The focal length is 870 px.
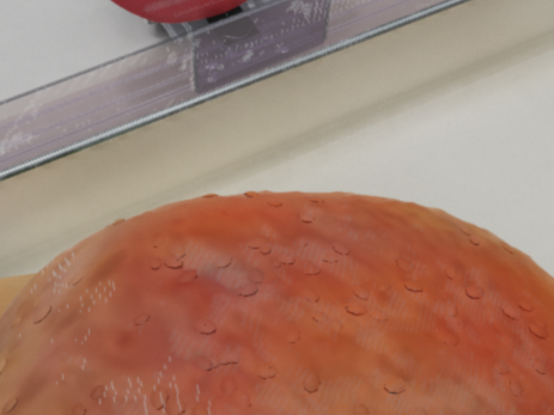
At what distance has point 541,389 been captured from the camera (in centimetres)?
10.0

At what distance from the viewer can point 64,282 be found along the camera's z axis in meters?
0.11

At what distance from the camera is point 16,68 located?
255 millimetres

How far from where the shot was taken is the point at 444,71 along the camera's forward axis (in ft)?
0.82

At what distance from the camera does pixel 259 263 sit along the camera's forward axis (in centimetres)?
10.6

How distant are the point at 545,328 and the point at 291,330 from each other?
0.03m

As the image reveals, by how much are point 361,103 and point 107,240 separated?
0.14 m

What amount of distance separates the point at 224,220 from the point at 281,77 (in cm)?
11.8

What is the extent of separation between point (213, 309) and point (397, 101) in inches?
6.21

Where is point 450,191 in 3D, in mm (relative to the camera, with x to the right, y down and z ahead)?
(47, -4, 233)

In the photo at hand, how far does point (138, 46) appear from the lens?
26.1 centimetres

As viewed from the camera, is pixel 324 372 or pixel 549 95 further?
pixel 549 95

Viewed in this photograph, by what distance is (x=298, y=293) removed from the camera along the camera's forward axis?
0.10 metres

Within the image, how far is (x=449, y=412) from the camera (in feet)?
0.31

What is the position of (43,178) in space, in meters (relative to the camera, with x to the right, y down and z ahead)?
(-0.055, -0.007, 0.208)

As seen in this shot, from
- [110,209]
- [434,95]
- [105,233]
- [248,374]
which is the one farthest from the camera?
[434,95]

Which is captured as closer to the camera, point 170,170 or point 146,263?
point 146,263

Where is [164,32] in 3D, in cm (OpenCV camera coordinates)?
(-3.4, -5.3, 26.5)

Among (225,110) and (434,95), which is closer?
(225,110)

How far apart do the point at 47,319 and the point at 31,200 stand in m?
0.11

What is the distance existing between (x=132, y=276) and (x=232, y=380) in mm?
20

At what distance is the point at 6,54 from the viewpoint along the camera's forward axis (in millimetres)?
257

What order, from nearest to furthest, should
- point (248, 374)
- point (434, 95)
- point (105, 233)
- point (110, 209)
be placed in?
point (248, 374)
point (105, 233)
point (110, 209)
point (434, 95)
